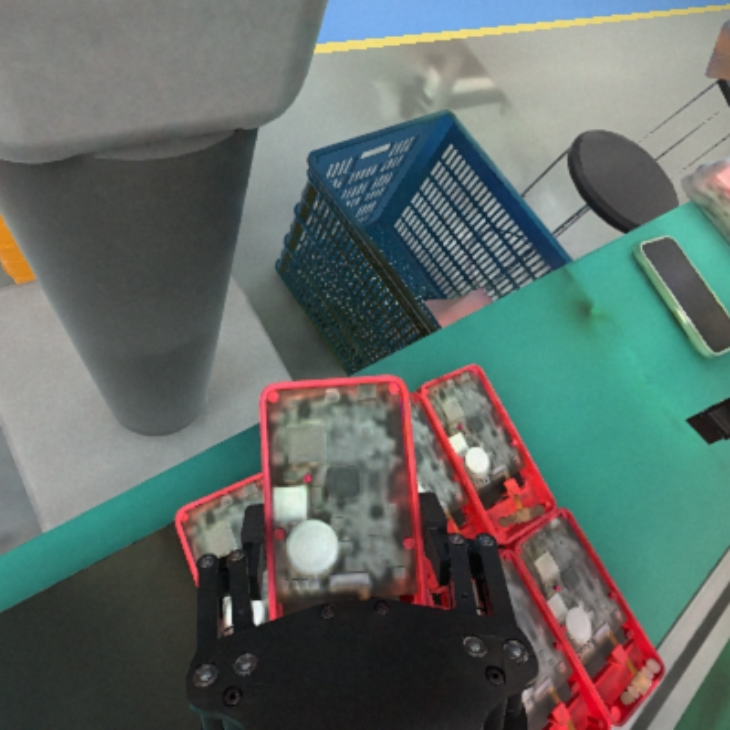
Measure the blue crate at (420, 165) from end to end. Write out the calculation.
Real size ~ 61.2 cm
Endpoints: (286, 286), (503, 174)
Size in pixels = sqrt((503 - 286)**2 + (286 - 174)**2) = 244 px
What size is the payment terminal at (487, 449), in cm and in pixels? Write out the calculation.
Real size ~ 12.4 cm
Endpoints: (448, 374), (529, 528)
Size in pixels = sqrt((529 - 448)**2 + (528 - 374)**2) = 174 px
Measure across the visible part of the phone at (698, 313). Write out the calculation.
Real size ~ 15.1 cm
Endpoints: (649, 241), (726, 352)
Size in pixels = sqrt((726 - 649)**2 + (352 - 241)**2) = 135 px
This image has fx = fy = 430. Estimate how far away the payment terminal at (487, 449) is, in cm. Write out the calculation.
Distance from the camera = focal length * real size / size in pixels = 430 * 12.4 / 174 = 30.6 cm
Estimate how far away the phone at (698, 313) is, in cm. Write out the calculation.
Distance from the camera = focal length * real size / size in pixels = 430 * 15.1 / 135 = 48.1 cm
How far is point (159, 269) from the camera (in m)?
0.286
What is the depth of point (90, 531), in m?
0.256
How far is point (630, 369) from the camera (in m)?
0.443
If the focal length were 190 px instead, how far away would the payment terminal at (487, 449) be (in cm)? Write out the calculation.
Distance from the camera = focal length * real size / size in pixels = 190 * 12.4 / 174 = 13.5 cm
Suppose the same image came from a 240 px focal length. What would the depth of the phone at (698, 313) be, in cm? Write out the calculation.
Distance from the camera = focal length * real size / size in pixels = 240 * 15.1 / 135 = 26.8 cm
